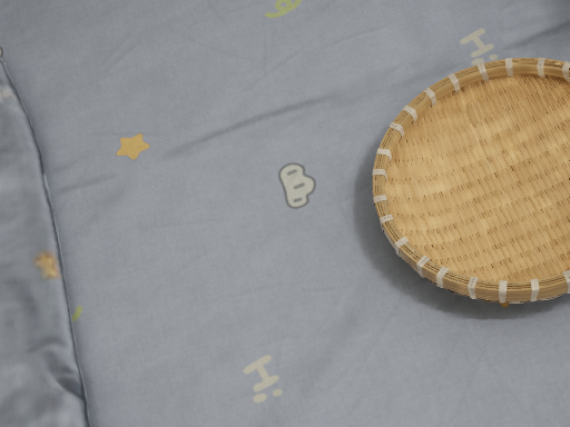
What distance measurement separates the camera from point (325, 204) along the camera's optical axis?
62.13 inches

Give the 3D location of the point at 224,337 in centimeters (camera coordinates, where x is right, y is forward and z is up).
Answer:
(-6.0, 151.3, -12.3)

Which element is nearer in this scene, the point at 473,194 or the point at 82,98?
the point at 473,194

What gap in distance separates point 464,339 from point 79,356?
0.385 m

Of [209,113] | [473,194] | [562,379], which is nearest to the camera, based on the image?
[562,379]

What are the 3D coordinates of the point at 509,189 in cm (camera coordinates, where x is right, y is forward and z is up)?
(22.8, 154.7, 2.4)

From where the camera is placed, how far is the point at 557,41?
1638 millimetres

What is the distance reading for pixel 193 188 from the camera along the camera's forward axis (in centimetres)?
161.6

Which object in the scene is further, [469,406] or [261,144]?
[261,144]

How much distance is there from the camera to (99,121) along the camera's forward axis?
1685 millimetres

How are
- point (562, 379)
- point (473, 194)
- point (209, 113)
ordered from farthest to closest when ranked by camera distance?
point (209, 113), point (473, 194), point (562, 379)

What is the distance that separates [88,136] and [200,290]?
247 mm

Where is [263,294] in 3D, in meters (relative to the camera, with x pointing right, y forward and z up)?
(-0.022, 1.533, -0.081)

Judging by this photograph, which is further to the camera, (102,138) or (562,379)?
(102,138)

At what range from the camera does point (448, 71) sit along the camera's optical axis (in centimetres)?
164.2

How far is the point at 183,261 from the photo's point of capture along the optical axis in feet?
5.147

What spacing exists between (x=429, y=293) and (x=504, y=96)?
0.758 feet

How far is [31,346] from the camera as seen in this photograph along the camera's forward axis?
1508mm

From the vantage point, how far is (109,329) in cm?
154.0

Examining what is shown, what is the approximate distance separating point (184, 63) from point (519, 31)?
14.70 inches

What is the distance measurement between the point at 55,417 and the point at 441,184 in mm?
455

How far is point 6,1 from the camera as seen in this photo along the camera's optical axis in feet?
5.925

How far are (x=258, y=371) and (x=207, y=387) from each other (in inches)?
2.06
